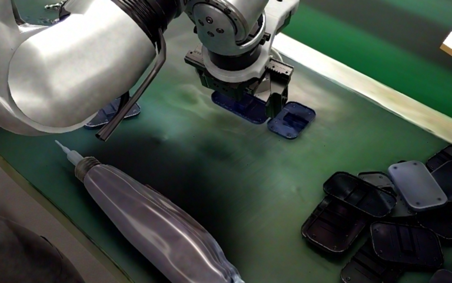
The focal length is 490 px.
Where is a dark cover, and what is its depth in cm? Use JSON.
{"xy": [341, 225], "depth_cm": 46.1}
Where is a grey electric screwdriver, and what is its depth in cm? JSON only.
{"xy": [110, 190], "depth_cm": 42.8}
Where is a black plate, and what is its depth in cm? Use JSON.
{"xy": [395, 235], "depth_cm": 45.8}
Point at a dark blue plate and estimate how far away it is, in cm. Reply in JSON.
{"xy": [293, 111], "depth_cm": 60.3}
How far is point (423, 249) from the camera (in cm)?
45.5
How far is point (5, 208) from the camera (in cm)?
136.4
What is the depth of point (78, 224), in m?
0.444
